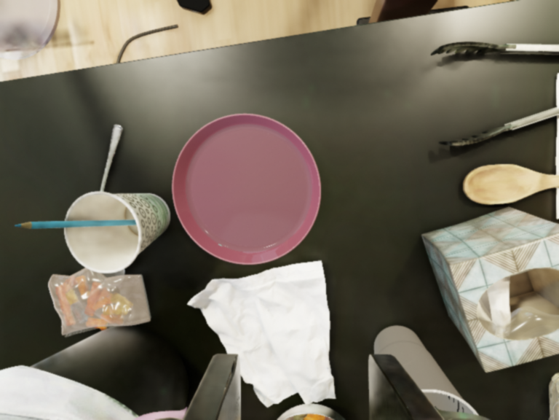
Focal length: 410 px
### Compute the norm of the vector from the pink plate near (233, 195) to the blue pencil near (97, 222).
Looks like 16.2cm.

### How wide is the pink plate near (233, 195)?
18.9cm wide.

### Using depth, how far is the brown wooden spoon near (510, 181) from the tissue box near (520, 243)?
It's about 13.5cm.

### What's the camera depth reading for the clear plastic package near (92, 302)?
The depth is 54.9cm.

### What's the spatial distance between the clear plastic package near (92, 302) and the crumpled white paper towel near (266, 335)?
roughly 23.9cm

